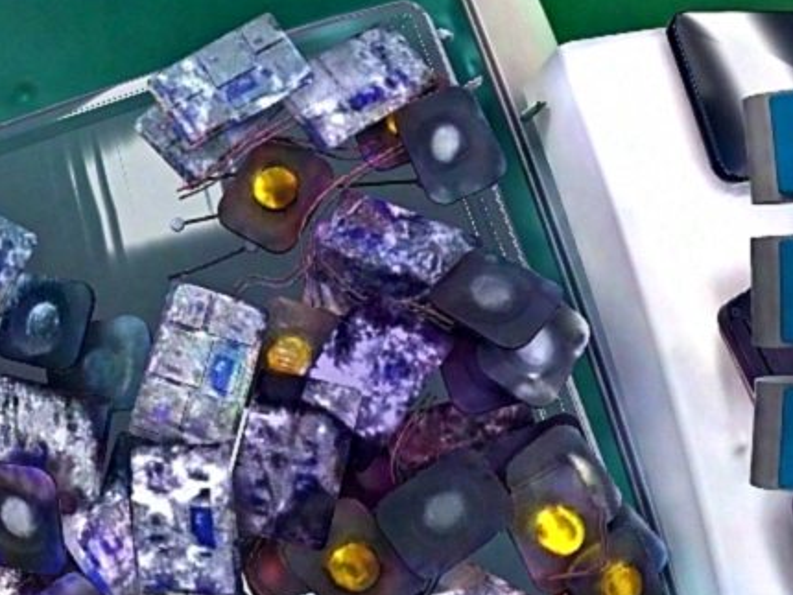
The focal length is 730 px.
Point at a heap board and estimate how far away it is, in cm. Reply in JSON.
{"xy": [205, 568], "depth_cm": 24.2}
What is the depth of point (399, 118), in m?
0.314
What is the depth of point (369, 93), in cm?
31.6
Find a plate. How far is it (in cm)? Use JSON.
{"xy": [270, 199], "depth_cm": 29.9}
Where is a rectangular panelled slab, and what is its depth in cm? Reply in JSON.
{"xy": [183, 373], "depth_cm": 26.8}
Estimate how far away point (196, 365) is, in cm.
27.1
